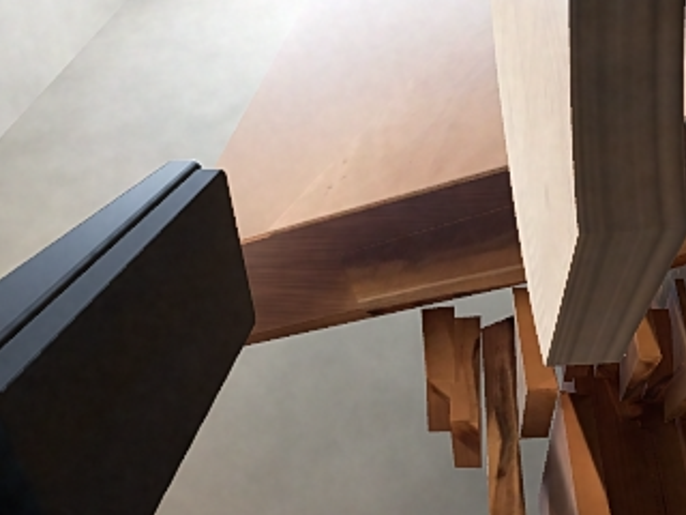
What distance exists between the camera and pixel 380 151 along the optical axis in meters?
1.350

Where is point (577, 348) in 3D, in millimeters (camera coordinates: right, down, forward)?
(62, 23, 154)

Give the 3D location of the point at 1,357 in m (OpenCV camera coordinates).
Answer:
(-0.022, 0.006, 0.047)

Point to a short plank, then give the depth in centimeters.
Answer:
(571, 492), 98.4 centimeters

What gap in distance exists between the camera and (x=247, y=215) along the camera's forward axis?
1383mm

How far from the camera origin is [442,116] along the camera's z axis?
134.9 cm

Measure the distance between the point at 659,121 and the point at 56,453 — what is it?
0.340 feet

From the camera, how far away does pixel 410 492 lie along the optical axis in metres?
1.778

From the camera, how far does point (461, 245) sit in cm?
131.3

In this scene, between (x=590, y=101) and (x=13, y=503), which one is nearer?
(x=13, y=503)

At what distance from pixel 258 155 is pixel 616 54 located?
59.96 inches

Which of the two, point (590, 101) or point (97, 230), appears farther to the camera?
point (590, 101)

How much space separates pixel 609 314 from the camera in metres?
0.136

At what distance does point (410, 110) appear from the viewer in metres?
1.435

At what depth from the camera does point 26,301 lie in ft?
0.170

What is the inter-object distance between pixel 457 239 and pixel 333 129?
1.407ft

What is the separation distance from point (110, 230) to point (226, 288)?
0.018m
